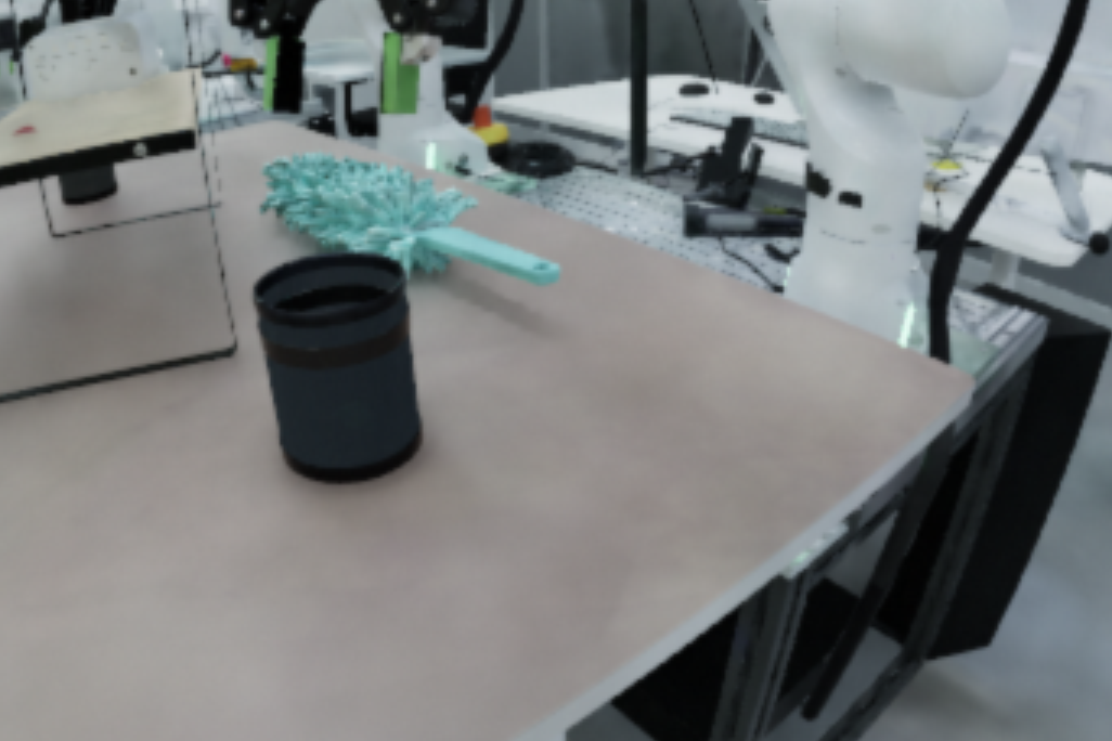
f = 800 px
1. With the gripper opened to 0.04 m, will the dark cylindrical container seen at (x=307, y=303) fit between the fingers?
No
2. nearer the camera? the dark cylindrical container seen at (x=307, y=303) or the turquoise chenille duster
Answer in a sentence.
In this photo, of the dark cylindrical container seen at (x=307, y=303) and the turquoise chenille duster, the one closer to the camera is the dark cylindrical container.
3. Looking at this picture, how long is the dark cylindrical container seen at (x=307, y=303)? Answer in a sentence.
Based on the photo, the length of the dark cylindrical container seen at (x=307, y=303) is estimated at 0.126 m.
